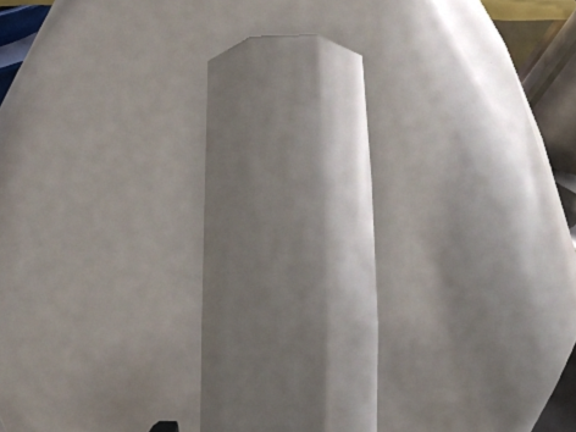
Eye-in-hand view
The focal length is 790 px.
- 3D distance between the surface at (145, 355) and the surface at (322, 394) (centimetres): 4
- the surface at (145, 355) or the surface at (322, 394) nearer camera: surface at (322, 394)
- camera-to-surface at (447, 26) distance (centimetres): 11
